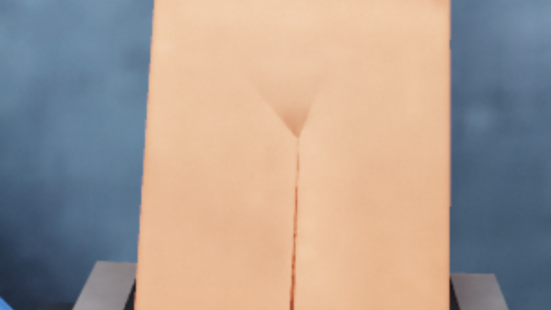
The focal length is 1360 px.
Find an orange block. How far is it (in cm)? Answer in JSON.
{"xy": [249, 234], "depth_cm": 13.5}
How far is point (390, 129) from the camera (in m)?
0.138
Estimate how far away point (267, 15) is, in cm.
14.2
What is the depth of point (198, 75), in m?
0.140
